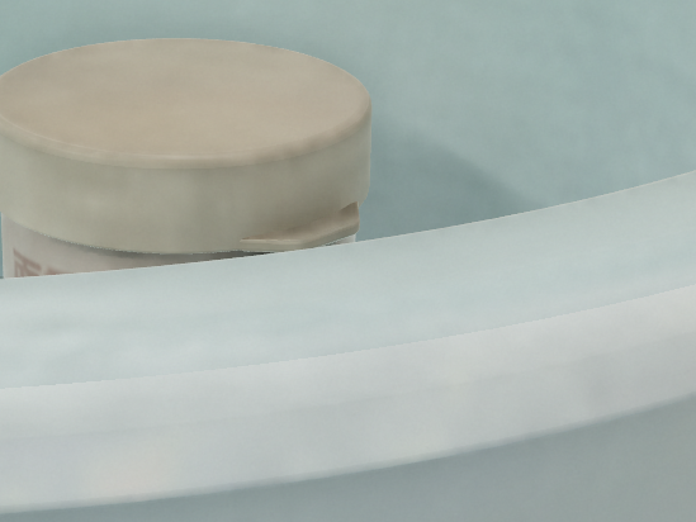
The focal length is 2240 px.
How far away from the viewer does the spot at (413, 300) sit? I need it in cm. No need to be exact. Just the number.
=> 15
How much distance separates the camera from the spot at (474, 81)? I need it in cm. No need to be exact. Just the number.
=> 34
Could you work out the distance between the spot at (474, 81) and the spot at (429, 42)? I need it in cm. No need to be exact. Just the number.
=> 1
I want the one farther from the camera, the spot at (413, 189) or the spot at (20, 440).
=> spot at (413, 189)
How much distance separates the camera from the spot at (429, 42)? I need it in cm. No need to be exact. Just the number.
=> 35
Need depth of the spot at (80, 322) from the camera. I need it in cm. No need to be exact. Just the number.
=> 14
